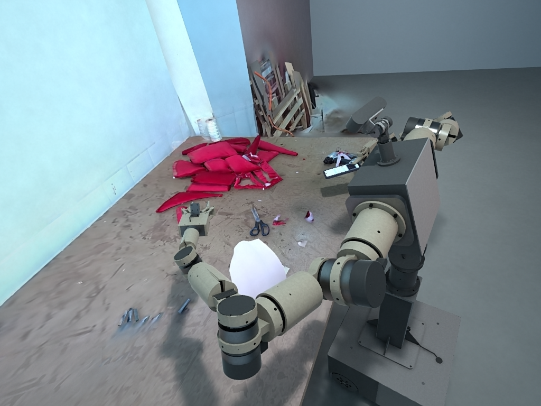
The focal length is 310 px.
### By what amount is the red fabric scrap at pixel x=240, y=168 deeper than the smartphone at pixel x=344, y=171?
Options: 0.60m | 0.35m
0.35m

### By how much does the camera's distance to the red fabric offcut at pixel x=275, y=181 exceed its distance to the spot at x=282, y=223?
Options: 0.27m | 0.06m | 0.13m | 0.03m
0.27m

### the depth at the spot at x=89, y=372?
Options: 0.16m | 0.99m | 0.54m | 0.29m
0.99m

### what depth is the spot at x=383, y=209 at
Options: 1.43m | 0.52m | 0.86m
0.86m

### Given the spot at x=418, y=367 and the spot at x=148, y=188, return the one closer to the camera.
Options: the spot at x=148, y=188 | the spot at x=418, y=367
the spot at x=418, y=367

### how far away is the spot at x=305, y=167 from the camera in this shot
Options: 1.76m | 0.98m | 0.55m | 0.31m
1.76m

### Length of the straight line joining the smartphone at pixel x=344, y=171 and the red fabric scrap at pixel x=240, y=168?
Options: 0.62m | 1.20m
0.62m

